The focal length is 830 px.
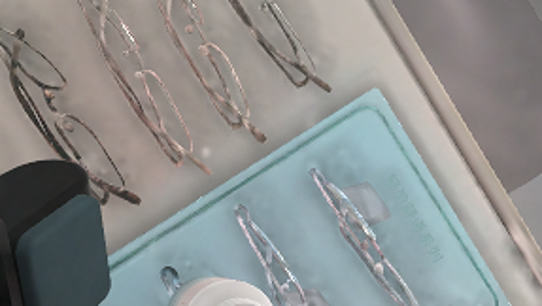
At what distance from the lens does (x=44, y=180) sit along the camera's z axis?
0.149 m

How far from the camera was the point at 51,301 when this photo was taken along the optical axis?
0.462 ft

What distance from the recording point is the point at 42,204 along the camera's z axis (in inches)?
5.57

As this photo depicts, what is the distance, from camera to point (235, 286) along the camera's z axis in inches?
10.70

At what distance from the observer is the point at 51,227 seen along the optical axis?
138 mm

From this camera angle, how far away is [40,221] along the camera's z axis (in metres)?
0.139
